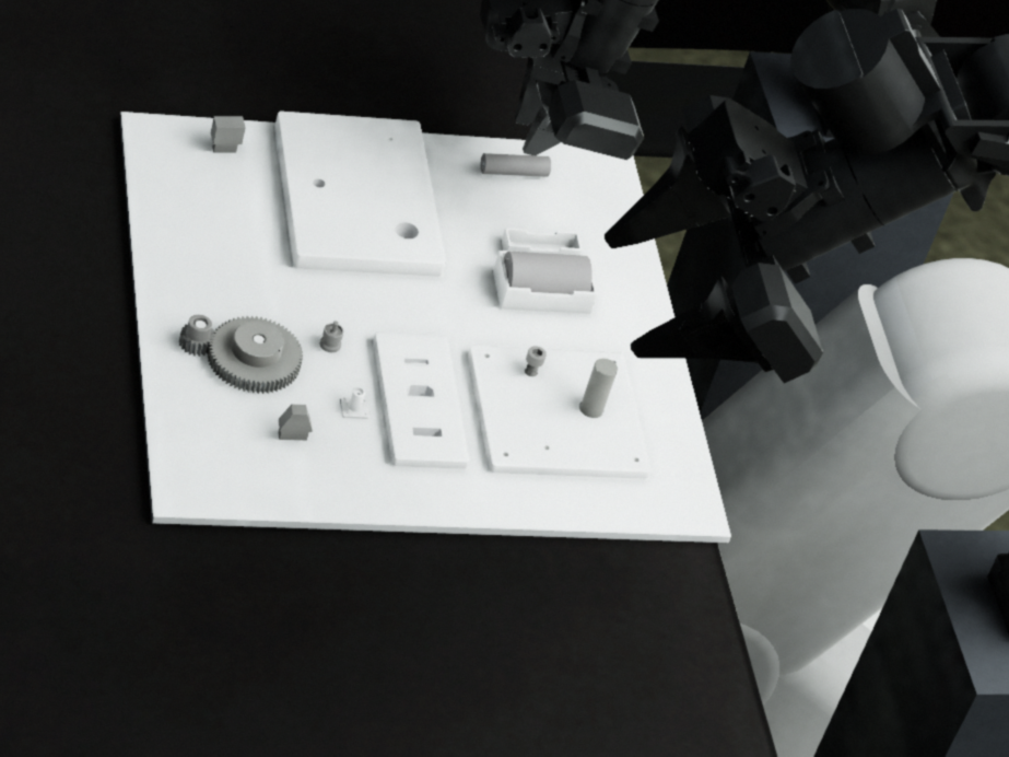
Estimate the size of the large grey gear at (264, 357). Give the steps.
Actual size ~ 6.2 cm
Edges: (208, 343), (300, 366)
Size in pixels = sqrt((300 - 208)**2 + (366 - 343)**2) = 95 px
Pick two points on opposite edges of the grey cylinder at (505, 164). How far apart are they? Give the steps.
Actual size ~ 5.2 cm
Edges: (480, 163), (550, 166)
Size in pixels = sqrt((550 - 480)**2 + (166 - 163)**2) = 70 px
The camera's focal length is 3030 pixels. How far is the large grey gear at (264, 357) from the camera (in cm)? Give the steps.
Distance from the camera = focal length * actual size / size in pixels = 3030 * 6.2 / 95 = 197.7 cm
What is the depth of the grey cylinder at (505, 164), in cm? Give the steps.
Distance from the camera = focal length * actual size / size in pixels = 3030 * 5.2 / 70 = 225.1 cm
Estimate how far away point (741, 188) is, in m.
1.658
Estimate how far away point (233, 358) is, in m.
2.005
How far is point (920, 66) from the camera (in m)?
1.656
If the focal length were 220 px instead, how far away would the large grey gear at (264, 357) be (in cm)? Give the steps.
Distance from the camera = focal length * actual size / size in pixels = 220 * 6.2 / 95 = 14.4 cm
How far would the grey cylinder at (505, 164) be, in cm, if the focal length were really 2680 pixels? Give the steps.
Distance from the camera = focal length * actual size / size in pixels = 2680 * 5.2 / 70 = 199.1 cm
